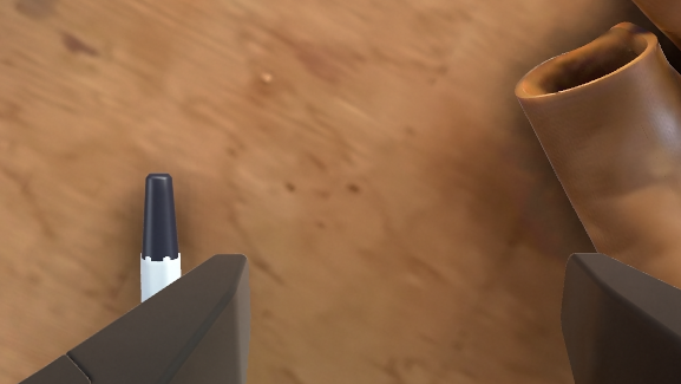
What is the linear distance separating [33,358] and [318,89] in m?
0.083

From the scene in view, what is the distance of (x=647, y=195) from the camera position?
0.161 metres

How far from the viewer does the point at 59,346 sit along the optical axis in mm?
188

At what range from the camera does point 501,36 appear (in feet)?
0.582

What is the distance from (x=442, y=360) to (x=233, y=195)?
0.057 meters

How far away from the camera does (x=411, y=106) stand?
0.180 meters

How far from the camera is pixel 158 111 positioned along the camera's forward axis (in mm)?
179

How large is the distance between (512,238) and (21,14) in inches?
4.27

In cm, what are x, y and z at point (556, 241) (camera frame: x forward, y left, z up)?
(18.6, -4.5, -1.0)

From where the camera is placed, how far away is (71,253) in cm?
18.4

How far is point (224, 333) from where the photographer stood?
0.300 ft

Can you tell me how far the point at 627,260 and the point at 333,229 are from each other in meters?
0.058

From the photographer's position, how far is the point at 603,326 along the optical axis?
0.317 feet

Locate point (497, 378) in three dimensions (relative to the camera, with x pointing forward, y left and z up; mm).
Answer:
(191, -34, -40)
